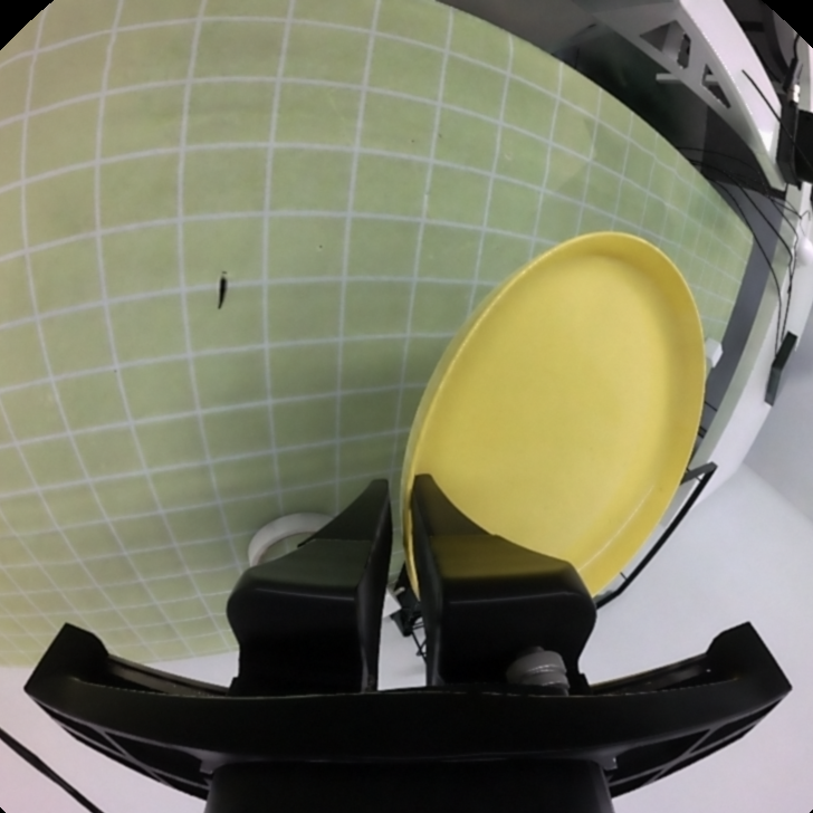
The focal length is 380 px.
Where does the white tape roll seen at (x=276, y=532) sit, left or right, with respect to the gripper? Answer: Confirmed: left.
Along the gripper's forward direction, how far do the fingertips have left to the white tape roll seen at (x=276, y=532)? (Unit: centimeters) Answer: 13.0 centimeters in the pointing direction.
